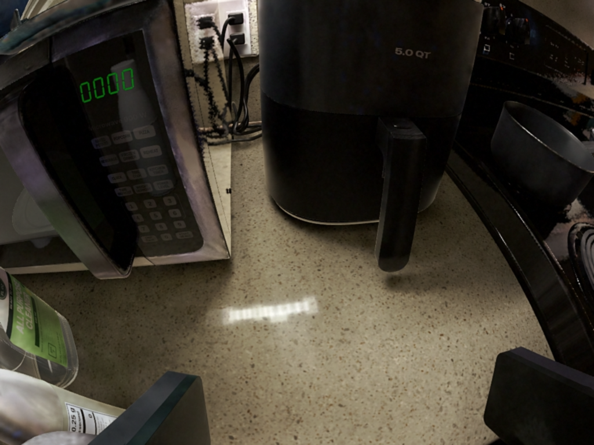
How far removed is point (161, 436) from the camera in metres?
0.03

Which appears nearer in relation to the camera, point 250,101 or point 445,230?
point 445,230

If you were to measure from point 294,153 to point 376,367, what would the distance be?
23.3 centimetres

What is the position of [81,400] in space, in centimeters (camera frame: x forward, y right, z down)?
(12.7, -15.3, 12.6)

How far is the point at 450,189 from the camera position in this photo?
16.43 inches

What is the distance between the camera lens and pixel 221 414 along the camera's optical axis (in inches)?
8.12

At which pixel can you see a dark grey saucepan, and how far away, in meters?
(528, 164), 0.289 meters

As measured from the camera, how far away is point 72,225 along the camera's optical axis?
0.17 meters

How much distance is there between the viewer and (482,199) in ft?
1.18

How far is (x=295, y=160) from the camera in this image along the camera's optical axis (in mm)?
293

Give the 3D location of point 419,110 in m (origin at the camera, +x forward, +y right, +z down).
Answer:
(0.241, 0.120, -0.110)

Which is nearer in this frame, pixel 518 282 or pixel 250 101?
pixel 518 282

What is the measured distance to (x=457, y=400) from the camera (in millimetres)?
205

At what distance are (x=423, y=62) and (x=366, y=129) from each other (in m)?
0.09

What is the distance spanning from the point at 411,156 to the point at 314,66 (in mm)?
115

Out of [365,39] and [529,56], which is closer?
[365,39]

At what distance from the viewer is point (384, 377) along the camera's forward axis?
23.0cm

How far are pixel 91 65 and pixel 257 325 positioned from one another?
26.9 centimetres
